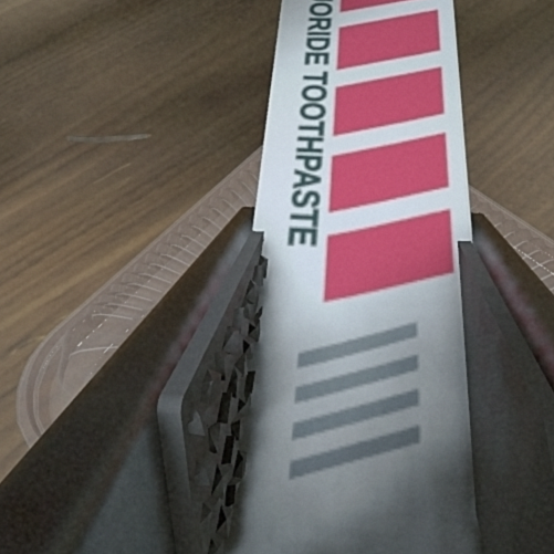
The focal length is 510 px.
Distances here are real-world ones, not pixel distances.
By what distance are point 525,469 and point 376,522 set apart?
2.4 centimetres

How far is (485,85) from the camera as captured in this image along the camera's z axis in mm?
233

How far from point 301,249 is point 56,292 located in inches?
6.72

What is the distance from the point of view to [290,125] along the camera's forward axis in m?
0.09

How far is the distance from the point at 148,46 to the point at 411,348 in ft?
0.83

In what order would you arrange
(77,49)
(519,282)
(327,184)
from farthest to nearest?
(77,49) → (327,184) → (519,282)

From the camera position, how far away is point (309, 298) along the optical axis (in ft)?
0.24

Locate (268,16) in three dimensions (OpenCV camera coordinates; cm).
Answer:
(-0.4, -13.9, 26.8)

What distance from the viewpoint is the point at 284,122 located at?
86 millimetres

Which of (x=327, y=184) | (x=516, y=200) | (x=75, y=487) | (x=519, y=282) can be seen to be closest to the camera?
(x=75, y=487)

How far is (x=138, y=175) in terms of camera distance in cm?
23.8

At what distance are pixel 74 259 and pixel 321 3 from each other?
0.540 ft

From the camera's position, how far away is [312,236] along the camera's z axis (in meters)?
0.08

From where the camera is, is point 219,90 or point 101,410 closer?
point 101,410

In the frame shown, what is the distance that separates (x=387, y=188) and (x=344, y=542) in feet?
0.16

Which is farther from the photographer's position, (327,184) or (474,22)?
(474,22)

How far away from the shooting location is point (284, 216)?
0.08 meters

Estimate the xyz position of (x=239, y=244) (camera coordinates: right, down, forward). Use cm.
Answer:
(-0.5, -0.5, 7.3)

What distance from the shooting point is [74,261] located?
22.4 centimetres

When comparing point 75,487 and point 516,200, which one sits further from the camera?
point 516,200

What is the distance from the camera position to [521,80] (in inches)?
9.14

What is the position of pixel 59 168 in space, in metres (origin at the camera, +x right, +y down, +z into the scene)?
(-0.099, -0.050, 0.244)
